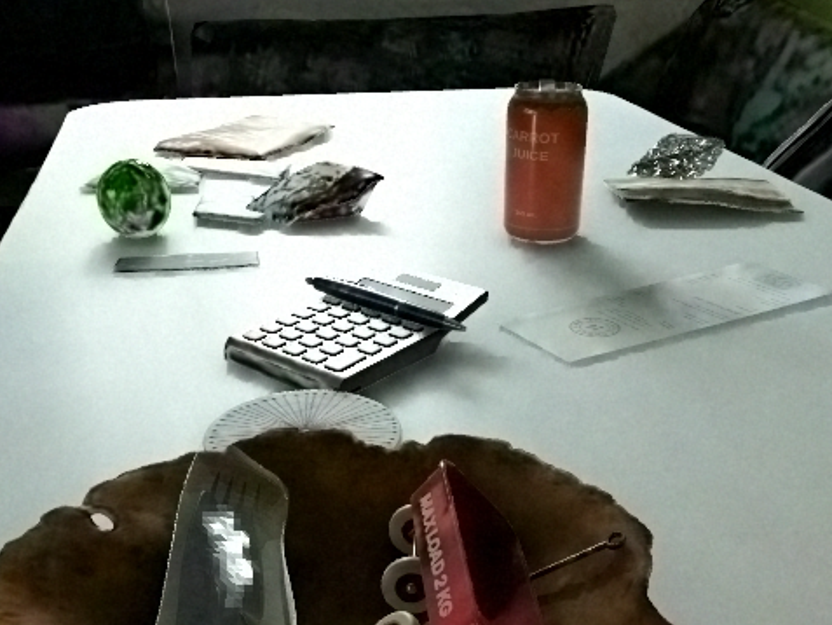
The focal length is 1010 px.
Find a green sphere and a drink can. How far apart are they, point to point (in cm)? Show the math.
Green sphere: at (142, 194), depth ~ 82.2 cm
Drink can: at (557, 168), depth ~ 80.7 cm
Gap across the image ~ 33.8 cm
Depth gap = 82.2 - 80.7 = 1.5 cm
Straight-line distance = sqrt(gap across the image**2 + depth gap**2) = sqrt(33.8**2 + 1.5**2) = 33.8 cm
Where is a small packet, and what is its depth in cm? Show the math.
Position in the image: (293, 196)
Edges: (256, 198), (378, 182)
Apparent size = sqrt((378 - 256)**2 + (198 - 182)**2) = 123 px
Real size ~ 11.0 cm
Depth = focal length * real size / apparent size = 1010 * 11.0 / 123 = 90.3 cm
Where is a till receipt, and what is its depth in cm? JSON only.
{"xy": [569, 322], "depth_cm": 68.4}
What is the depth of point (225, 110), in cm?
136.0
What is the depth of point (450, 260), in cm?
80.4
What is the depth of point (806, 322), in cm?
69.2
